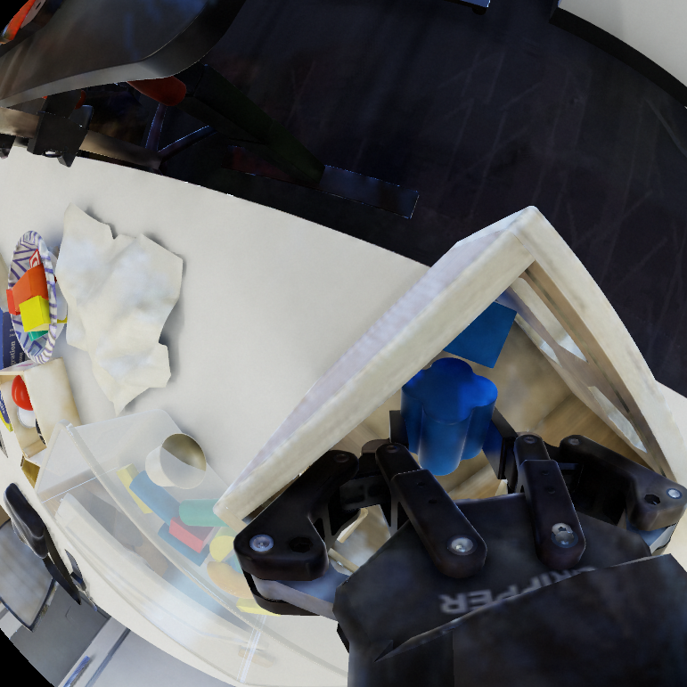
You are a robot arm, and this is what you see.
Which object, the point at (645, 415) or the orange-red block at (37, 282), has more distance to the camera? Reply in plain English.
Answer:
As for the point at (645, 415) and the orange-red block at (37, 282), the farther away is the orange-red block at (37, 282).
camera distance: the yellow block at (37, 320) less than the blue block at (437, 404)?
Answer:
nope
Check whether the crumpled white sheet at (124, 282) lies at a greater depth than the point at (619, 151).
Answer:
nope
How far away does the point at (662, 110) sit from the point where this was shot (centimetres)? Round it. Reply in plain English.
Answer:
Along the camera's viewing axis, the point at (662, 110) is 57 cm out.
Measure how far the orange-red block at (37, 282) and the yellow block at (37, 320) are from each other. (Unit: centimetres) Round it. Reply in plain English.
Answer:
In the real scene, the orange-red block at (37, 282) and the yellow block at (37, 320) are separated by 4 cm, point to point.
